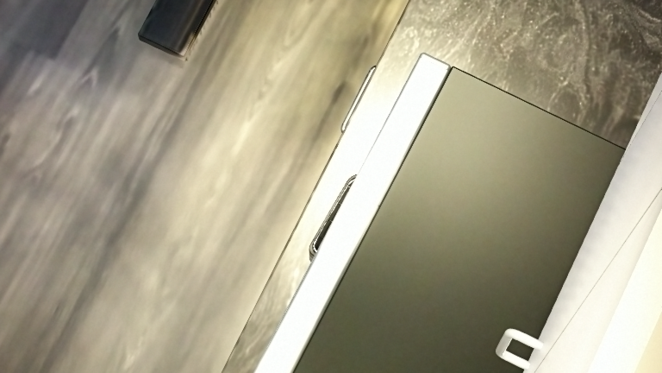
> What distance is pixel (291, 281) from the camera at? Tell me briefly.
Depth: 2.25 m.
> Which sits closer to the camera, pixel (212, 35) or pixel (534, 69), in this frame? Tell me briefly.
Should be pixel (534, 69).
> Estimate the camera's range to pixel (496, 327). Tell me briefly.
1.78 m, roughly.
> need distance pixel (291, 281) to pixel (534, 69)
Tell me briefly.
0.40 m or so.
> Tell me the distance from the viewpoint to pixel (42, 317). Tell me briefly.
Roughly 3.12 m.
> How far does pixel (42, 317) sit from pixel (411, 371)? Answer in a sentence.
They're about 1.46 m apart.
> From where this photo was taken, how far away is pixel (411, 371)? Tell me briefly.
About 1.77 m from the camera.
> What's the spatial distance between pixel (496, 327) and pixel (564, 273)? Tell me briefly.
About 0.08 m, straight-line.
